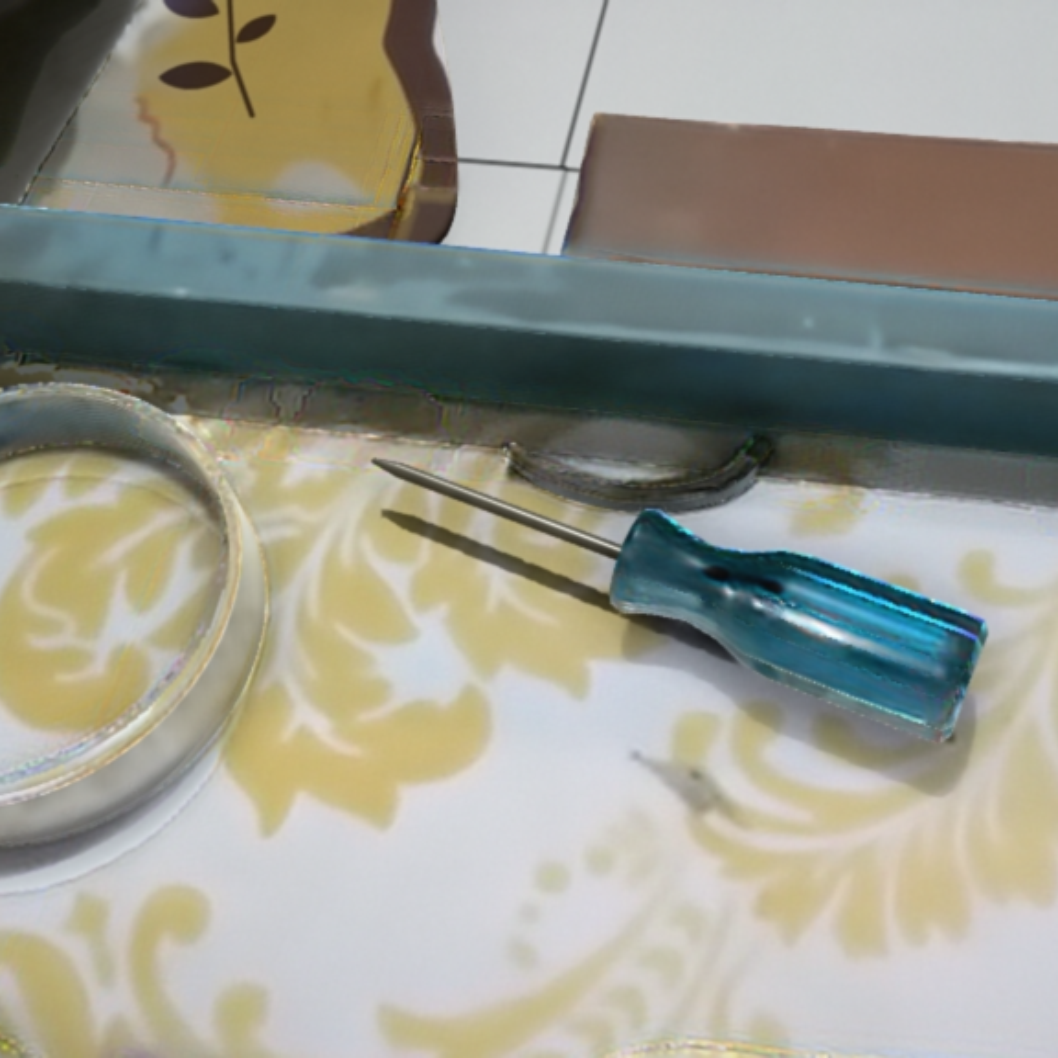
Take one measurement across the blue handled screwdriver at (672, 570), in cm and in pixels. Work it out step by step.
Real span: about 10.8 cm
Opposite edges: (383, 459), (969, 684)
Span in pixels = sqrt((969 - 383)^2 + (684 - 459)^2) = 628 px
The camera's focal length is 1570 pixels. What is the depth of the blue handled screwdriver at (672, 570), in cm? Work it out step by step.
Distance = focal length * real span / span in pixels = 1570 * 10.8 / 628 = 27.0 cm
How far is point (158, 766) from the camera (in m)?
0.256
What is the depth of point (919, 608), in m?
0.248
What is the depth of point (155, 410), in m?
0.277
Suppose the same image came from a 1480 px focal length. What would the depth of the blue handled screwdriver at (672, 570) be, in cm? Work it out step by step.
Distance = focal length * real span / span in pixels = 1480 * 10.8 / 628 = 25.5 cm
